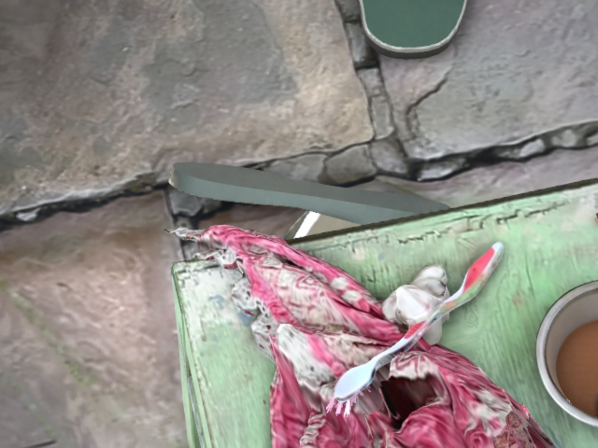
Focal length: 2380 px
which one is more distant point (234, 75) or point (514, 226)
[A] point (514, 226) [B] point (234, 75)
[B] point (234, 75)
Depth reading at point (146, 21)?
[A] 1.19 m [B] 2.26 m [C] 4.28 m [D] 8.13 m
[B] 2.26 m
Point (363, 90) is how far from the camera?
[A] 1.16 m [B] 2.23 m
[B] 2.23 m
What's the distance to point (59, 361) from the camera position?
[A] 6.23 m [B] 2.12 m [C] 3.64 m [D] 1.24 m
[B] 2.12 m
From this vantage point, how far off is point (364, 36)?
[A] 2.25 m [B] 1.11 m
[A] 2.25 m
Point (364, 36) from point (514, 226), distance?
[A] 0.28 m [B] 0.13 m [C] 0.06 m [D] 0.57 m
[D] 0.57 m
